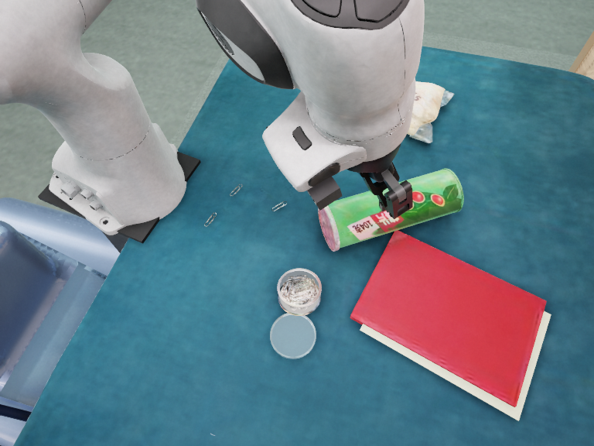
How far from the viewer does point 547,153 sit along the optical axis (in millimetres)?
727

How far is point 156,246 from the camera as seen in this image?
655 millimetres

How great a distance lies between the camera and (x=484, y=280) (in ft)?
1.979

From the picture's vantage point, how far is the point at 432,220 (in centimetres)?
66.7

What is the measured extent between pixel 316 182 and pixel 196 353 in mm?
322

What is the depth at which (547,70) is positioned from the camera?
2.720ft

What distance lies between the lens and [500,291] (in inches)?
23.42

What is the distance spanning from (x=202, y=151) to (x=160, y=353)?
343 mm

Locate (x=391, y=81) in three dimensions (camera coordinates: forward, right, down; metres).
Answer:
(0.269, 0.059, -0.088)

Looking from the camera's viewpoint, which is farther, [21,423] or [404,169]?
[21,423]

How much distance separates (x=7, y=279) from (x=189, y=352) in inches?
13.12

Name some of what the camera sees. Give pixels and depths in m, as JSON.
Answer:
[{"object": "red book", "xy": [431, 287], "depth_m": 0.600}, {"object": "white sheet", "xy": [399, 348], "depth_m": 0.563}, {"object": "clear round lid", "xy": [296, 334], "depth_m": 0.580}]

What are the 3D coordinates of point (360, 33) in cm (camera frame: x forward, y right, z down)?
(22.8, 3.3, -10.0)

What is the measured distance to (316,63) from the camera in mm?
254

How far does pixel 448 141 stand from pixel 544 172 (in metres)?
0.159

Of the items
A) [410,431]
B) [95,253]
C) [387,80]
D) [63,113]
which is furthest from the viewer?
[95,253]

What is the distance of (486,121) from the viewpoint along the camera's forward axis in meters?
0.767

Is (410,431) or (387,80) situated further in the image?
(410,431)
